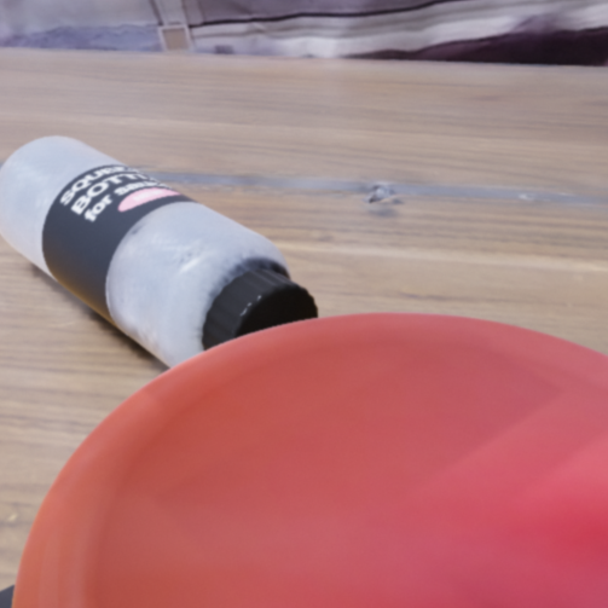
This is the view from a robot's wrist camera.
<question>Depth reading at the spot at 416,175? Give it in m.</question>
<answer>~0.521 meters</answer>
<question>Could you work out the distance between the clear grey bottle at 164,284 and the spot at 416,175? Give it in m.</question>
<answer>~0.250 meters</answer>
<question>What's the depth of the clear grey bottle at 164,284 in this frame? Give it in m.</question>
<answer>~0.312 meters</answer>
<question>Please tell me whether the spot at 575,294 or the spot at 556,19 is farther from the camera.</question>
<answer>the spot at 556,19</answer>
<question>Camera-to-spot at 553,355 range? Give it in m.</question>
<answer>~0.109 meters</answer>
